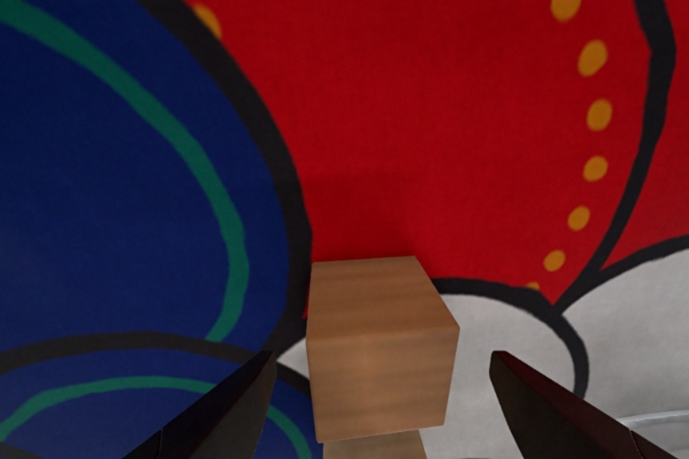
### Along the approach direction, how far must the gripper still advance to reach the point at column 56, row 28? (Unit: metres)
~0.022 m

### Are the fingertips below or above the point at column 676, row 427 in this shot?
above

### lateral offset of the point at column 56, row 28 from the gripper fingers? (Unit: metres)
left 0.102 m

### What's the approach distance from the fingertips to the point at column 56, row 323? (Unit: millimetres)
~33 mm

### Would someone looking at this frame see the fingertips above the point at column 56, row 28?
no

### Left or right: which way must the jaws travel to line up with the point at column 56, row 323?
left

